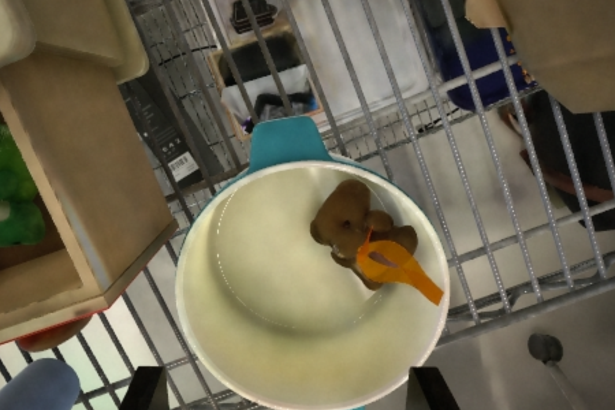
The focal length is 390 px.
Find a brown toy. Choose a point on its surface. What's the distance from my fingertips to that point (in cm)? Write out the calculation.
Where the fingertips would meet: pixel (287, 372), depth ≈ 12.1 cm
Brown toy: pixel (353, 239), depth ≈ 20.3 cm
Forward = object depth - fingertip depth = 20.3 - 12.1 = 8.2 cm
Right of the fingertips ≈ 3.6 cm
Down from the fingertips ≈ -2.6 cm
Distance = √(forward² + right² + down²) = √(8.2² + 3.6² + (-2.6)²) = 9.3 cm
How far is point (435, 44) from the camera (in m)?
0.56
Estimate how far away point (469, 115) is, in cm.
79.7
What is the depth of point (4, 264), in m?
0.23
